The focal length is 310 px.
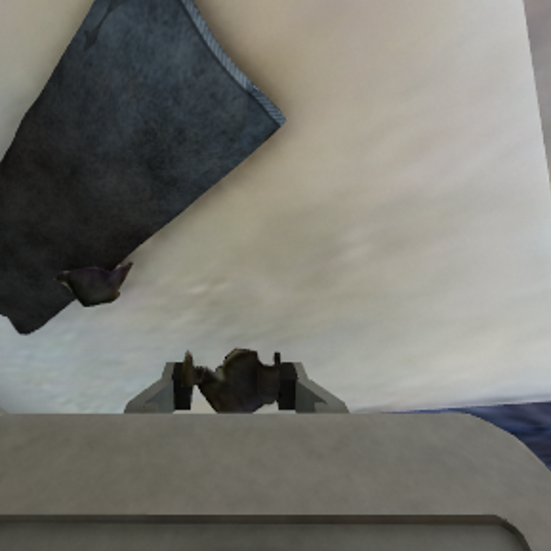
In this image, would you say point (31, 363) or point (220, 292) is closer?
point (220, 292)

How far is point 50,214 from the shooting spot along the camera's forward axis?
0.143 m

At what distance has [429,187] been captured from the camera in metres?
0.145

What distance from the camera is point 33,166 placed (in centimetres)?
12.4

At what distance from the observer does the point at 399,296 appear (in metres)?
0.187

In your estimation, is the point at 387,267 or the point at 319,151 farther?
the point at 387,267

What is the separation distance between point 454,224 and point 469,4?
85 mm

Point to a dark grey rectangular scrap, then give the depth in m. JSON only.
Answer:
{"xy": [155, 94], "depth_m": 0.104}

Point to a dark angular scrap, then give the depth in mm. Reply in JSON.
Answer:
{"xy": [256, 387], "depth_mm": 177}

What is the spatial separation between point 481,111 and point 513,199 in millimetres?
43

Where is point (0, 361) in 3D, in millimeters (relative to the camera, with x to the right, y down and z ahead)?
(-280, 83, 278)

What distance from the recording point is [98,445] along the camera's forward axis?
0.103 meters

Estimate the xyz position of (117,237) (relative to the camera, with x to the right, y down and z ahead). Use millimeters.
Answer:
(-88, -23, 152)

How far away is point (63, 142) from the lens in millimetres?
119

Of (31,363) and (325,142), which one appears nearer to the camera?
(325,142)

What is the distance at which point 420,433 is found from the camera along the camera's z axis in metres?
0.128

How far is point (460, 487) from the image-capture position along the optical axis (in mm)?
111

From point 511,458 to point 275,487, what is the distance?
79mm

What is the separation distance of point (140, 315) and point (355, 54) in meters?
0.200
